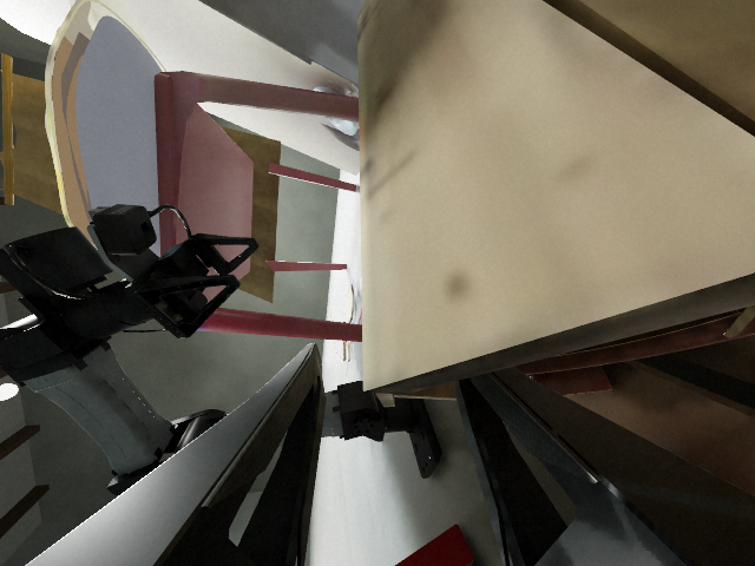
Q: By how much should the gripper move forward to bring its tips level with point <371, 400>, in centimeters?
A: roughly 20.4 cm
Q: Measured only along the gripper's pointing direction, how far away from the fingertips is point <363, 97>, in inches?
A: roughly 1.8 in
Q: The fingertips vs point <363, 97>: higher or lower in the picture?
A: lower
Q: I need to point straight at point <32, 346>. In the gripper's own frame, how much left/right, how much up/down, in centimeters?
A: left 37.0 cm, down 12.0 cm
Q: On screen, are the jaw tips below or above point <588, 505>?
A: above
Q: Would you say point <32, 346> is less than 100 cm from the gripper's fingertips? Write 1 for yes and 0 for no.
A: 1
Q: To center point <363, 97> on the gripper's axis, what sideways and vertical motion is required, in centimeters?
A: left 0.7 cm, up 8.6 cm
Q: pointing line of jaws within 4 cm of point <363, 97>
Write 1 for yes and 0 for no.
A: 0
